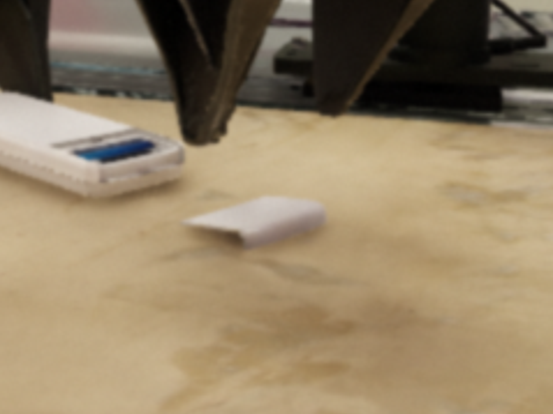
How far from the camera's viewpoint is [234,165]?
18.55 inches

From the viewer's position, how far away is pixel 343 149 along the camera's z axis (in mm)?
506

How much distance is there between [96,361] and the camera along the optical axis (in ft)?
0.905

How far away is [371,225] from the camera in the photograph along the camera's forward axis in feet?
1.283

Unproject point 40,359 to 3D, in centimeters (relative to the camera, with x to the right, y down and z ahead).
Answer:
(-6.3, 4.1, 27.7)

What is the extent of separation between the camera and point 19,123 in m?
0.458

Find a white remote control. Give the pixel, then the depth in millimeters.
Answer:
(45, 142), 430 millimeters

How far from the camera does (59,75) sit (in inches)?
25.94

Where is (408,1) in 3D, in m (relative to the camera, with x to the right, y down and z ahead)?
(0.047, -0.073, 0.350)

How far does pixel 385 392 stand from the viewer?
260 millimetres

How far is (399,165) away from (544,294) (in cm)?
16.4

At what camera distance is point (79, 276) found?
33.5cm
